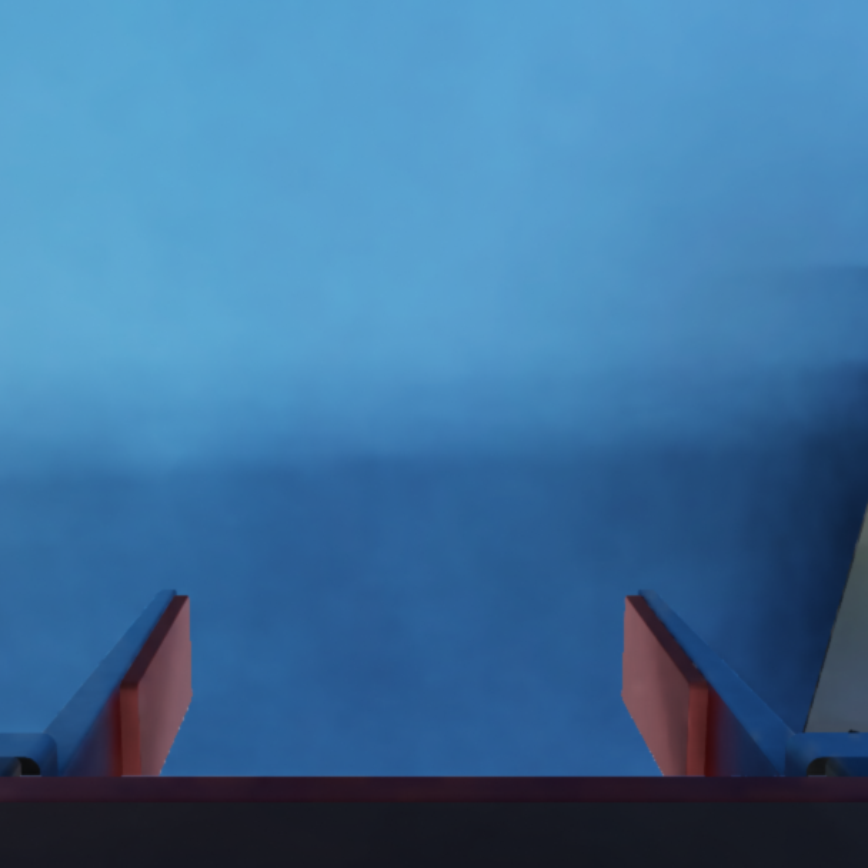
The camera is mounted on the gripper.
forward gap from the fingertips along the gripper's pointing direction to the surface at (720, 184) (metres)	0.379
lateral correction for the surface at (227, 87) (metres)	left by 0.094
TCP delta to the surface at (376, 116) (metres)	left by 0.009, up by 0.164, forward by 0.365
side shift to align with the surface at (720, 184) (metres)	right by 0.198
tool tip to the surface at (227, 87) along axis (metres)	0.360
